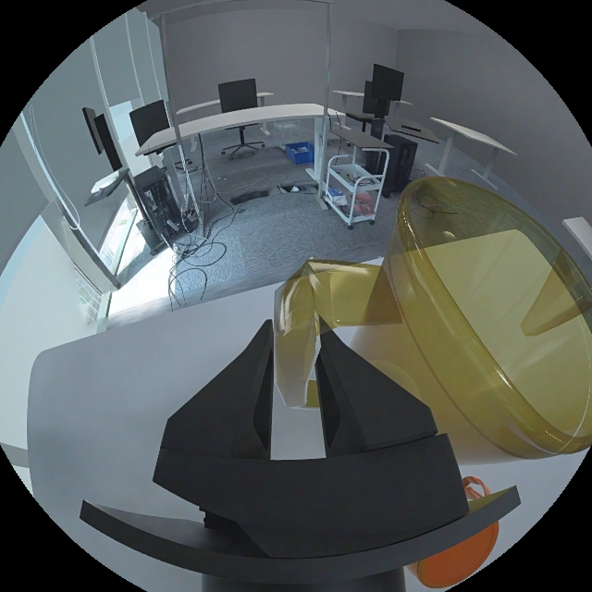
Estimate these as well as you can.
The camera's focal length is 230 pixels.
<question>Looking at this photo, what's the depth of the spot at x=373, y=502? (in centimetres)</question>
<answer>3</answer>
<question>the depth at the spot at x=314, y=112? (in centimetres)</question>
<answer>137</answer>
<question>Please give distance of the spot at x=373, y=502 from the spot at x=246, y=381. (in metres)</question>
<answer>0.05</answer>
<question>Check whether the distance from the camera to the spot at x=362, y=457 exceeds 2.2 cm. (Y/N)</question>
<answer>Y</answer>
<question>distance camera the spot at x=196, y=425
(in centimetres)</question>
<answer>4</answer>
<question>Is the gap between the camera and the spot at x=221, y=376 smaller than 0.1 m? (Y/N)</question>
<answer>Y</answer>
